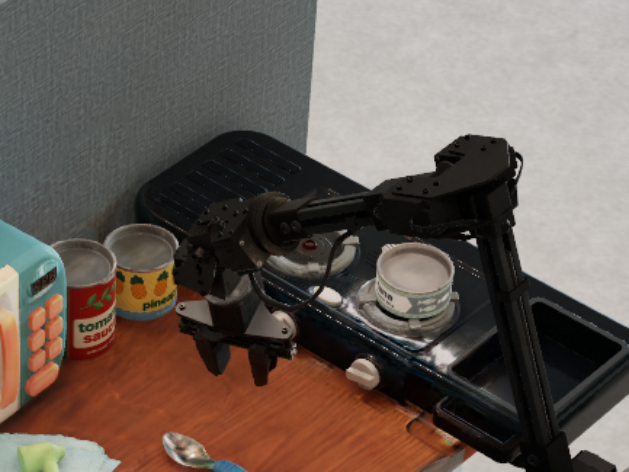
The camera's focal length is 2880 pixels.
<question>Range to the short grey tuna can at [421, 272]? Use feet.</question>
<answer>8.1 feet</answer>
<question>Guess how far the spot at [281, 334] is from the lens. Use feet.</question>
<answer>7.6 feet</answer>
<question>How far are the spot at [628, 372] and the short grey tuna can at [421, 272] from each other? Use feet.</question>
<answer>0.6 feet</answer>
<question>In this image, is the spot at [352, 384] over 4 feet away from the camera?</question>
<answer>yes</answer>
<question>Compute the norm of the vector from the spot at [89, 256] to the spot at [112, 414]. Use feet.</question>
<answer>0.5 feet</answer>
